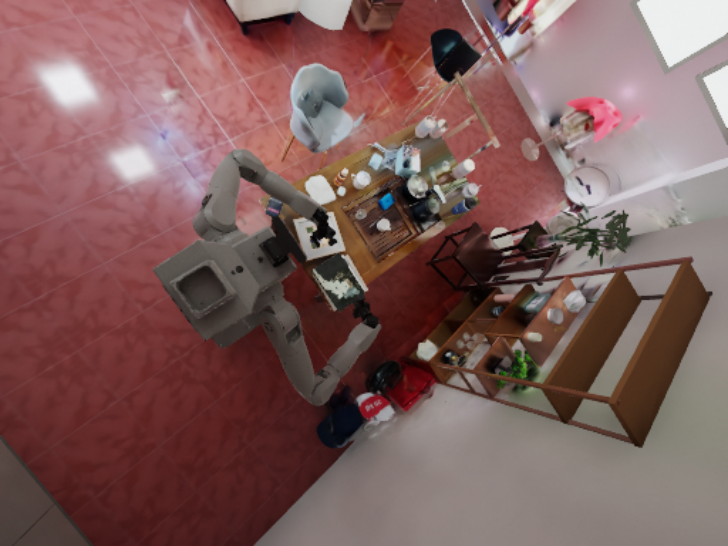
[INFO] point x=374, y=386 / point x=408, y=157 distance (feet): 5.8
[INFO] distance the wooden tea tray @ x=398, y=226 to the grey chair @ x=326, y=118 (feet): 3.4
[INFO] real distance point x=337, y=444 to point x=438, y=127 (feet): 8.2
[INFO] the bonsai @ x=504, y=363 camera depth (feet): 6.5
